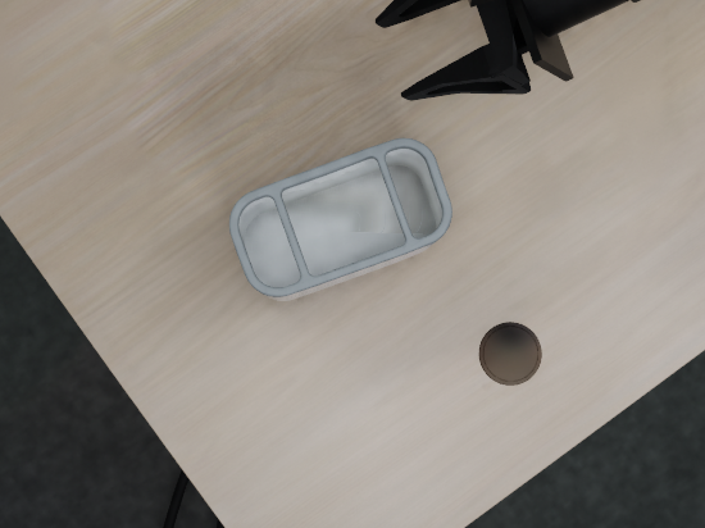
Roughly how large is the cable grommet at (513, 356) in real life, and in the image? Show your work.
True span ≈ 4.8 cm
Edge pixels: (488, 331), (533, 376)
Apparent span = √((533 − 488)² + (376 − 331)²) = 64 px
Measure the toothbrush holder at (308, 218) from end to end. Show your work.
True span ≈ 15.1 cm
Edge pixels: (238, 257), (443, 183)
Apparent span = √((443 − 238)² + (257 − 183)²) = 218 px
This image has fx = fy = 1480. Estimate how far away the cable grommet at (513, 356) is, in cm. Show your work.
Distance = focal length × true span / apparent span = 1480 × 4.8 / 64 = 111.0 cm
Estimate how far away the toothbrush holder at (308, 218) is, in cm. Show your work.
Distance = focal length × true span / apparent span = 1480 × 15.1 / 218 = 102.5 cm
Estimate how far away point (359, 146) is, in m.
1.142
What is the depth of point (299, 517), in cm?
111.5
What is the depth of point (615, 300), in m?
1.143
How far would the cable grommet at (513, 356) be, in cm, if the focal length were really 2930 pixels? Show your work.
Distance = focal length × true span / apparent span = 2930 × 4.8 / 64 = 219.8 cm
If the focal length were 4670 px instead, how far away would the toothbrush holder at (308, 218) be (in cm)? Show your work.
Distance = focal length × true span / apparent span = 4670 × 15.1 / 218 = 323.5 cm
